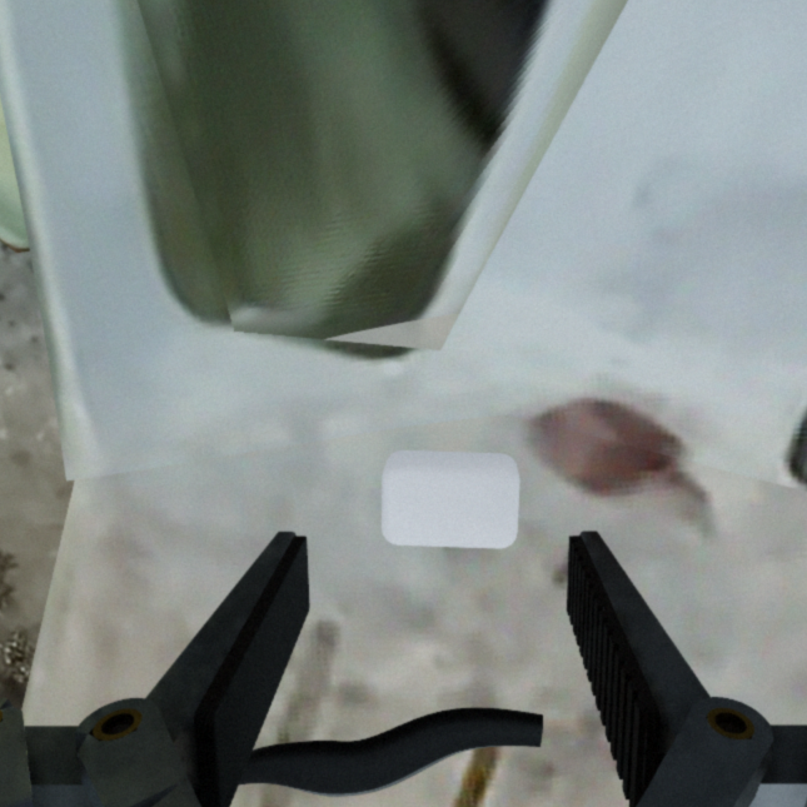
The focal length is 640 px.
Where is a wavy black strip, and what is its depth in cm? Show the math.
Location: (338, 758)
Edges: (244, 784), (542, 724)
Size in the image = sqrt((542 - 244)^2 + (784 - 724)^2) = 304 px
Real size: about 10.2 cm
Distance = focal length * real size / size in the image = 640 * 10.2 / 304 = 21.5 cm
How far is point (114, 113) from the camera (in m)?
0.154
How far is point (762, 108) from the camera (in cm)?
13.1
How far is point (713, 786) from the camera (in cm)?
7.7
